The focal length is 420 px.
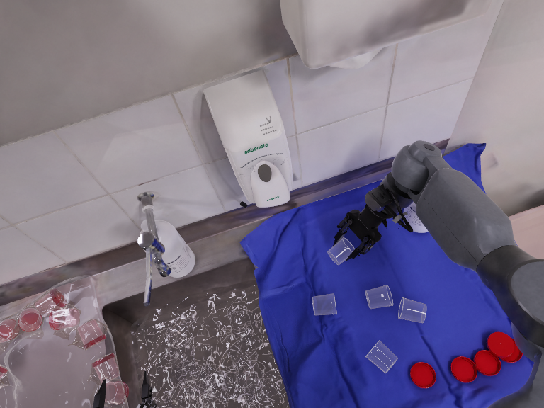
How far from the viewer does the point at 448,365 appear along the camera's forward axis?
2.981 feet

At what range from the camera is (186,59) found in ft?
2.151

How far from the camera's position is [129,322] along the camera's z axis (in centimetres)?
121.9

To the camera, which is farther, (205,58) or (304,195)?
(304,195)

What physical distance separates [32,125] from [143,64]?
0.691ft

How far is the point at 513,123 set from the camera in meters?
1.129

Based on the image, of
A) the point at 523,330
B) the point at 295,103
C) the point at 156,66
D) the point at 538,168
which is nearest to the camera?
the point at 523,330

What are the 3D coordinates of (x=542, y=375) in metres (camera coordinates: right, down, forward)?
(0.326, 0.207, 0.501)

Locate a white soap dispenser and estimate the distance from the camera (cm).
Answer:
[237,117], 68.6 cm

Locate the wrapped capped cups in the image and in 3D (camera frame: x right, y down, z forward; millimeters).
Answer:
[44,307], at (-562, 255, 1031)

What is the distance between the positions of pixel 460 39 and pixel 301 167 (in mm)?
415

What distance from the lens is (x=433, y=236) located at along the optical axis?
71.6cm

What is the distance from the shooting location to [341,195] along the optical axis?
1.140m

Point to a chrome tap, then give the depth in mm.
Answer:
(153, 247), 803 mm

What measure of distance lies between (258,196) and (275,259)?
0.306 m

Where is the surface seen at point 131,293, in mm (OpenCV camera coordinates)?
(-366, 233, 1085)

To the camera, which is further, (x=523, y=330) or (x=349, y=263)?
(x=349, y=263)

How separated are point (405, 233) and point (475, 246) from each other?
0.442 metres

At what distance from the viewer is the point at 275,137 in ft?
2.258

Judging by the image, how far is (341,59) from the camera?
57.9 centimetres
